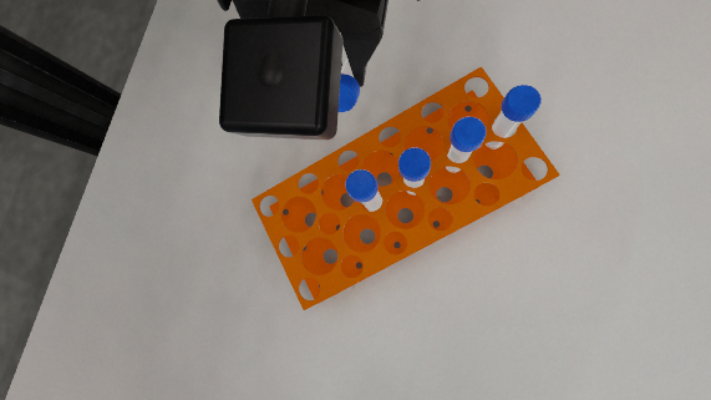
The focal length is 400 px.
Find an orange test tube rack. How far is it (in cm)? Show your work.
Location: (503, 165)
Edges: (369, 131), (432, 243)
Span in the image = √((432 - 369)² + (243 - 131)²) = 129 px
Physical span ≈ 10.2 cm
Distance from the camera = focal length · physical span / span in the image = 400 · 10.2 / 129 = 31.6 cm
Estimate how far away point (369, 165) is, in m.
0.366
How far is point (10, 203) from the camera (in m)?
1.429
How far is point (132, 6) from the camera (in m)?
1.456
